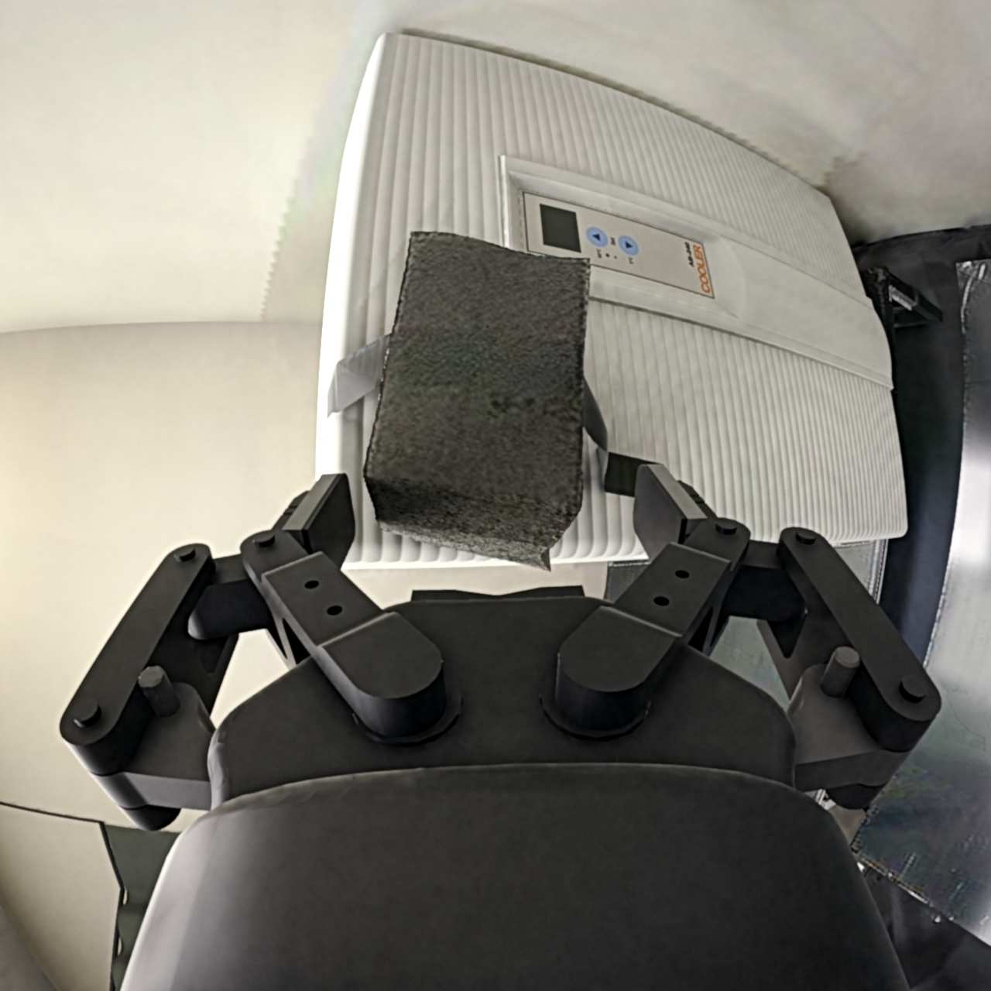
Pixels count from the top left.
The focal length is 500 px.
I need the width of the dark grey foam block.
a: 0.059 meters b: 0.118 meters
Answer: a: 0.059 meters
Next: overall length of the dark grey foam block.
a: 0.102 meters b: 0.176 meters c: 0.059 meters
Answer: a: 0.102 meters
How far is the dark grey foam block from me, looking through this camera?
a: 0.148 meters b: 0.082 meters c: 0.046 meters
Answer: a: 0.148 meters
